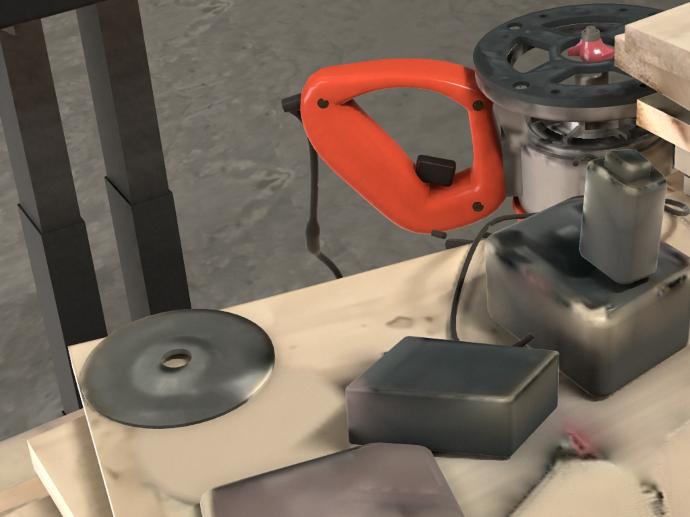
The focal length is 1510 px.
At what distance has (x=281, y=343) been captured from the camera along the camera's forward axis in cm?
81.7

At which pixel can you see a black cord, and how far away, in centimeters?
[313,238], 124.5 centimeters

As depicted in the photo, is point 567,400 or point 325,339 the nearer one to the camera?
point 567,400

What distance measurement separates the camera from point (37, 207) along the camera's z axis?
4.775 ft

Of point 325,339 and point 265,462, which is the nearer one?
point 265,462

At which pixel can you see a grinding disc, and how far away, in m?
(217, 350), 0.808 m

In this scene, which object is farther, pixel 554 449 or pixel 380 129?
pixel 380 129

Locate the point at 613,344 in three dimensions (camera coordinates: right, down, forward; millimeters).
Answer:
(129, 41, 728)

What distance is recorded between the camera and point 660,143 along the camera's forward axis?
1.060 metres

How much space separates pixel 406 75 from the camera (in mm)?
1066

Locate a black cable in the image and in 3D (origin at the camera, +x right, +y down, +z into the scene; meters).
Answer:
[459,242], at (0.068, -0.009, 0.900)

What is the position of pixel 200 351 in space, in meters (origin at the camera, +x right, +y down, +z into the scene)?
(-0.077, 0.049, 0.806)

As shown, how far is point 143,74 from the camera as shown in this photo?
1.448m

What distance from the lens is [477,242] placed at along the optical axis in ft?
2.856

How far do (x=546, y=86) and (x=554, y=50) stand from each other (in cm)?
6.0

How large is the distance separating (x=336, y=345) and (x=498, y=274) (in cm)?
9.6

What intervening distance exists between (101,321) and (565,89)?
688 mm

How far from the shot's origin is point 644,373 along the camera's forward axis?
759mm

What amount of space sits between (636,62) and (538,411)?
0.935 feet

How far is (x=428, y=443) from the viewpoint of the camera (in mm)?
717
